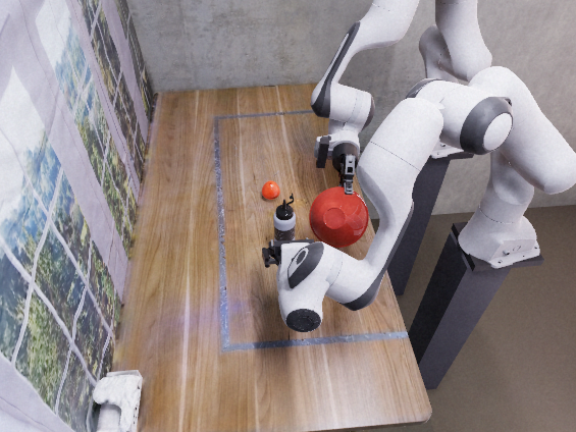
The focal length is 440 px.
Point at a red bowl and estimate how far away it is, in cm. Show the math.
Location: (341, 218)
Opposite edges: (312, 203), (365, 230)
Apparent size = √((365 − 312)² + (230 − 203)²) = 59 px
Physical size ≈ 16.2 cm
Depth = focal length × physical size ÷ apparent size = 440 × 16.2 ÷ 59 = 120.8 cm
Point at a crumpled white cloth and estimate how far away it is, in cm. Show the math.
Location: (122, 385)
Opposite edges: (92, 395), (134, 408)
Apparent size = √((134 − 92)² + (408 − 395)²) = 44 px
Physical size ≈ 9.7 cm
Depth = focal length × physical size ÷ apparent size = 440 × 9.7 ÷ 44 = 97.0 cm
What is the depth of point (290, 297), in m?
0.887
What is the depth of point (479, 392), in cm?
192.3
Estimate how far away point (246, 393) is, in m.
1.033
